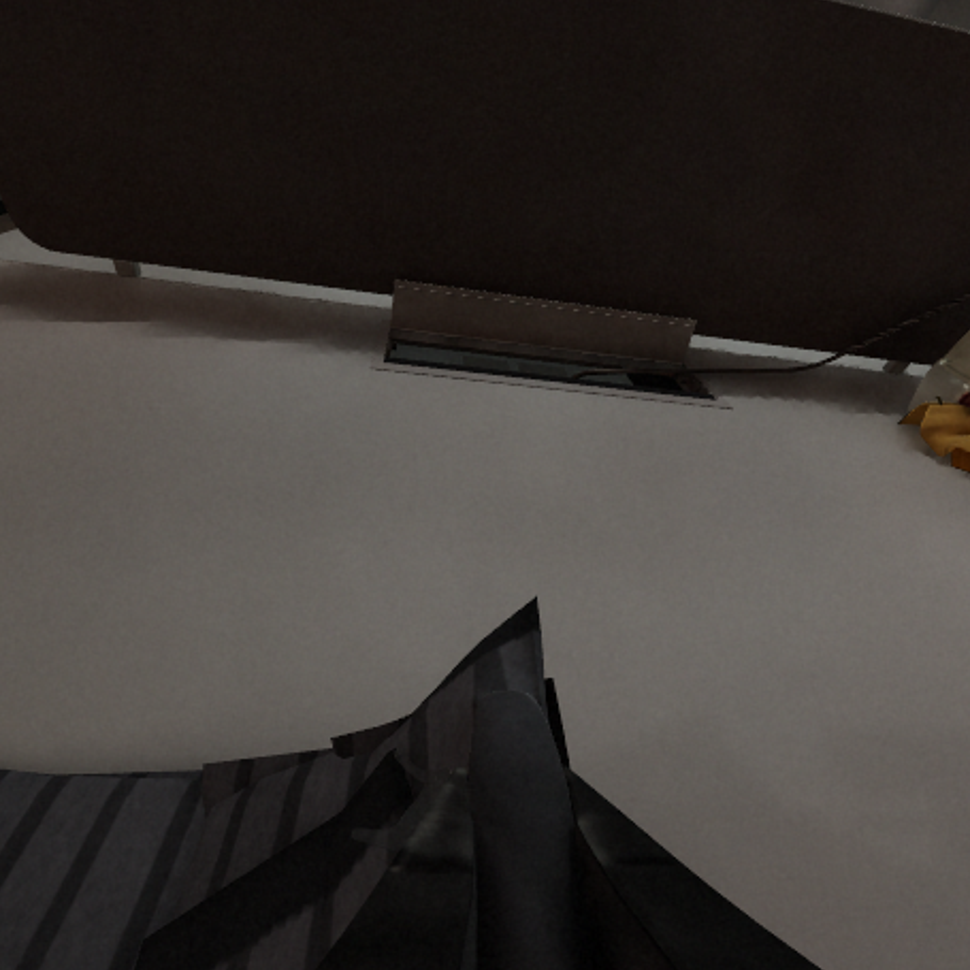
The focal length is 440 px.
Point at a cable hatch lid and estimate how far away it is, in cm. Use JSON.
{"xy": [655, 335], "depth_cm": 54.6}
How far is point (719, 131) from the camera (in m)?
0.45
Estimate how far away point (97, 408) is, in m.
0.33
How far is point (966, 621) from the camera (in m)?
0.29
